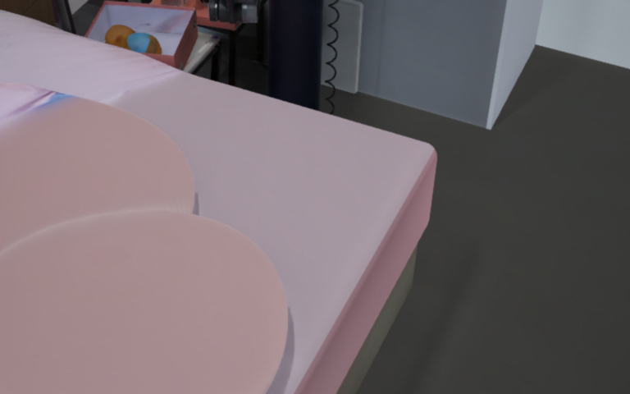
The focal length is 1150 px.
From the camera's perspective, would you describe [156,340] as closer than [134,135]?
Yes

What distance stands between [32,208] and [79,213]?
12.1 cm

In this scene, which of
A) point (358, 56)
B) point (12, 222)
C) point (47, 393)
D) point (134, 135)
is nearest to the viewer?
point (47, 393)

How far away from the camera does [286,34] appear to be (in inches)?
144.64

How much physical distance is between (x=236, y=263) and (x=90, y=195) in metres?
0.449

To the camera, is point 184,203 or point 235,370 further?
point 184,203

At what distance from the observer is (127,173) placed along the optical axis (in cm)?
301.1

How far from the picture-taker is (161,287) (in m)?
2.684

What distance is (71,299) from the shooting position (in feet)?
8.704

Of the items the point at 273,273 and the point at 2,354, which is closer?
the point at 2,354

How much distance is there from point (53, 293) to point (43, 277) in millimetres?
61

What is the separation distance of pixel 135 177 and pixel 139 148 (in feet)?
0.394

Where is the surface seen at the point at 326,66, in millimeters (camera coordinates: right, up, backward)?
(46, 497, -4405)

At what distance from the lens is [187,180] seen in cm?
304.7

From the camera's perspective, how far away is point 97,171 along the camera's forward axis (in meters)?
3.004

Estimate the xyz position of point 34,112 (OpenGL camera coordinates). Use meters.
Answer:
(-0.778, 0.233, -3.187)

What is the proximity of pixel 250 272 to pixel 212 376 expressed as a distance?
0.323 m

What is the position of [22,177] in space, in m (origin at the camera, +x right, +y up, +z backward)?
(-0.756, 0.050, -2.976)

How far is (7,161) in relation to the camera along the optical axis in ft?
9.912

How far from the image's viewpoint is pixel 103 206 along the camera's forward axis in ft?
9.567

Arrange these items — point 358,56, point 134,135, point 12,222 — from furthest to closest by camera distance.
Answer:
point 358,56 → point 134,135 → point 12,222

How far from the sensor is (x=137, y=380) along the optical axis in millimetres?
2504

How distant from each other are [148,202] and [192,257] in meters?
0.259
